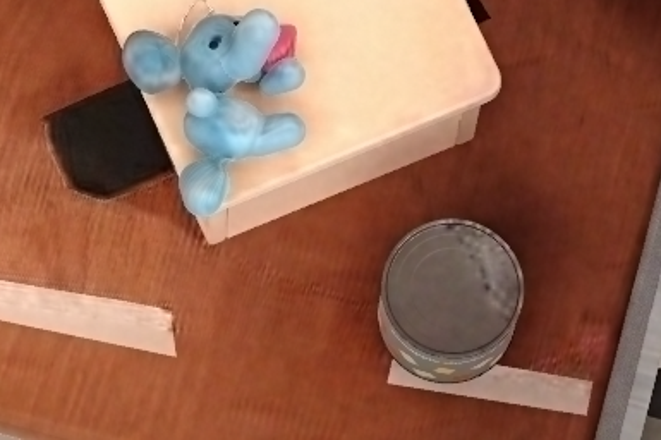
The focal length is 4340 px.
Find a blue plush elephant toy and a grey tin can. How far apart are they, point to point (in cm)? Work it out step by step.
Blue plush elephant toy: pixel (241, 52), depth ~ 188.5 cm
Grey tin can: pixel (476, 274), depth ~ 194.9 cm
Gap in the image plane ~ 14.6 cm
Depth gap = 194.9 - 188.5 = 6.4 cm
Straight-line distance = sqrt(gap in the image plane**2 + depth gap**2) = sqrt(14.6**2 + 6.4**2) = 15.9 cm
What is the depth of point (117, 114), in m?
2.02
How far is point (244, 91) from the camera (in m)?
1.92
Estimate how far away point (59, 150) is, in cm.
201.6
